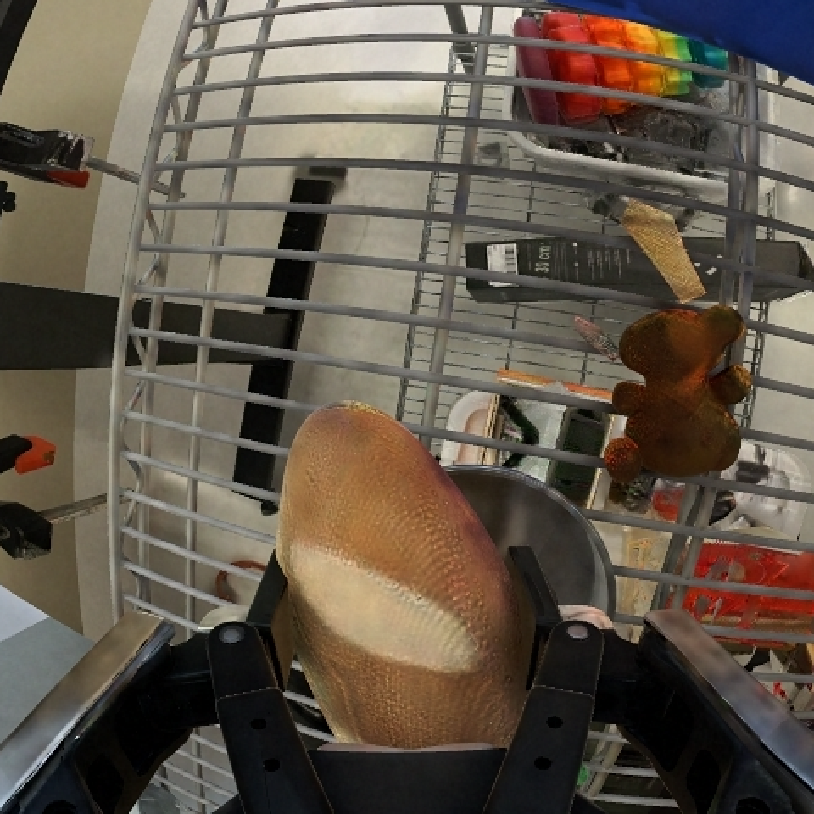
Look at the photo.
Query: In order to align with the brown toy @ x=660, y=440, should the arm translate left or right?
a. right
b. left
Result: a
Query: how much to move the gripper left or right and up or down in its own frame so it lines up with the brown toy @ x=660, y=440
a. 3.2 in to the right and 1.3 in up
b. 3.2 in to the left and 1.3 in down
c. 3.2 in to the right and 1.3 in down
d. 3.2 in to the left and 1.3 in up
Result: a
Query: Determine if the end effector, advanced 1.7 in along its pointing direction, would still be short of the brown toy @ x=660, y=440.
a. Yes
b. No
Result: b
